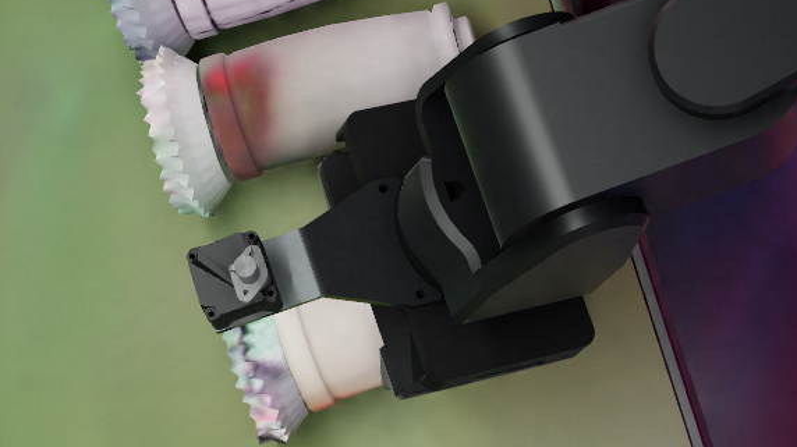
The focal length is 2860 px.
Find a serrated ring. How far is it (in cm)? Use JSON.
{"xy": [261, 351], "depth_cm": 105.9}
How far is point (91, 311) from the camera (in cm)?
114.0
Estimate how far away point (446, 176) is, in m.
0.948
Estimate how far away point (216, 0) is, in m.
1.106
